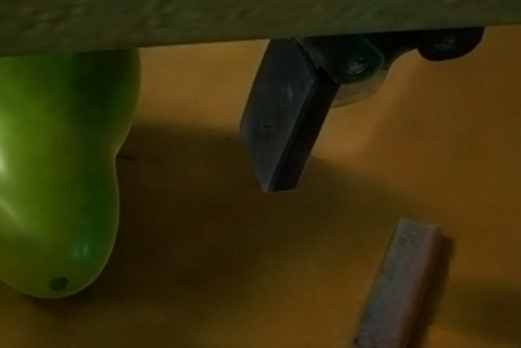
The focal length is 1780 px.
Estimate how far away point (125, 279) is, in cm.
41.0
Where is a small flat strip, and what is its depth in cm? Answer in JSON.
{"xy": [395, 314], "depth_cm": 40.5}
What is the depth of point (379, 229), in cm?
44.2
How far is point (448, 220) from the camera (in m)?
0.450
